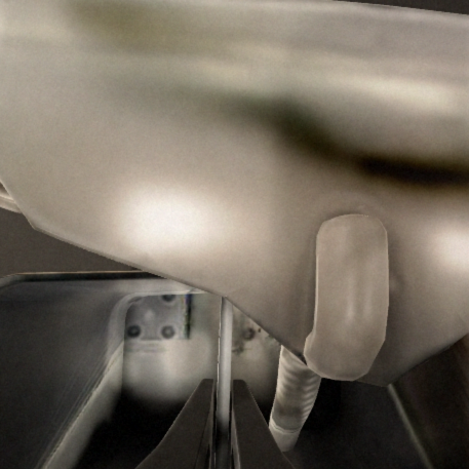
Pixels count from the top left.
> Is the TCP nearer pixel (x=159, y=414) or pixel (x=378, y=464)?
pixel (x=378, y=464)
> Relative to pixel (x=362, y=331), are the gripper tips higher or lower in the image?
lower
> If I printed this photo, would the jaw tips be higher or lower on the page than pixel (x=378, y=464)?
higher
